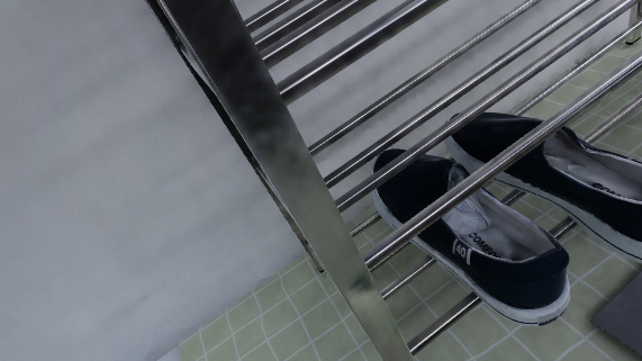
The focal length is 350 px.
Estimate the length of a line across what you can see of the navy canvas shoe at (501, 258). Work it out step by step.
True size: about 8.2 cm
Endpoints: (474, 292), (532, 220)
Size in the image = sqrt((532 - 474)^2 + (292 - 220)^2) = 92 px
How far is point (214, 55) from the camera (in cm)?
11.3
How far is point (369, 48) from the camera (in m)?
0.171
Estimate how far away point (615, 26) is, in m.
0.608
